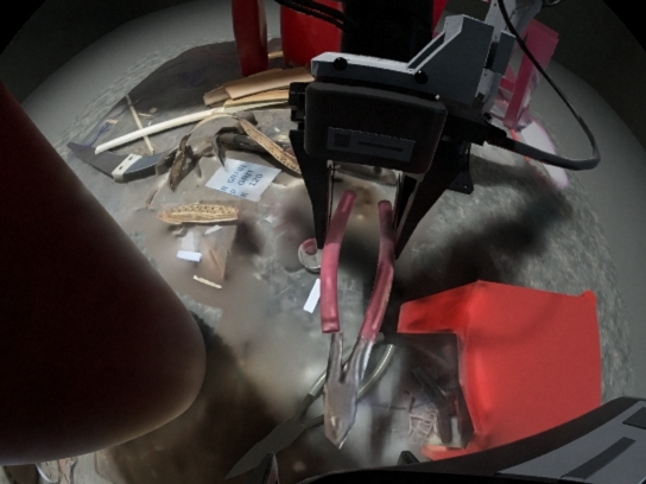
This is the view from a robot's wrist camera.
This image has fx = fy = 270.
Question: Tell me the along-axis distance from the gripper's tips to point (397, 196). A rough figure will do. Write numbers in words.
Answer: Twelve centimetres

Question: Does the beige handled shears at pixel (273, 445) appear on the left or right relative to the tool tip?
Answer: Left

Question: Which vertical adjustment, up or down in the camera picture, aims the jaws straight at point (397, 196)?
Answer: Up

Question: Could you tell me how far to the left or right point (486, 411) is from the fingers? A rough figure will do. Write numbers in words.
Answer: Thirteen centimetres to the right

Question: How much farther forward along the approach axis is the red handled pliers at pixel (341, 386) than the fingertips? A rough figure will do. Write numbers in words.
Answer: Five centimetres

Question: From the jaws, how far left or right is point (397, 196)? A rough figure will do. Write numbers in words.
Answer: Five centimetres to the right

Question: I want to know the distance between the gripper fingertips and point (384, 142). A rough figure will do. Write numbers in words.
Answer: Twelve centimetres

